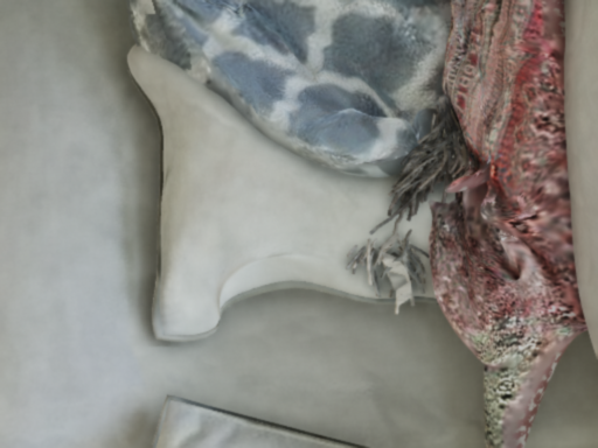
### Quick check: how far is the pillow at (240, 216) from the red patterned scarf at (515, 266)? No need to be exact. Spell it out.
twenty-seven centimetres

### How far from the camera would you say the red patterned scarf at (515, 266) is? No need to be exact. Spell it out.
one hundred eighty-seven centimetres

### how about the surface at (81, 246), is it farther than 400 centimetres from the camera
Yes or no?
no

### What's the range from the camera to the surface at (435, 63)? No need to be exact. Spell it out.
one hundred ninety-three centimetres

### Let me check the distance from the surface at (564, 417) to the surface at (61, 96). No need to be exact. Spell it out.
sixty centimetres

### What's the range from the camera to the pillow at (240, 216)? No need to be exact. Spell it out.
one hundred ninety-two centimetres

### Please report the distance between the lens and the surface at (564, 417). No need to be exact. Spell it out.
one hundred ninety-six centimetres

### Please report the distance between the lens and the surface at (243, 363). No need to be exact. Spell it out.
one hundred ninety-seven centimetres

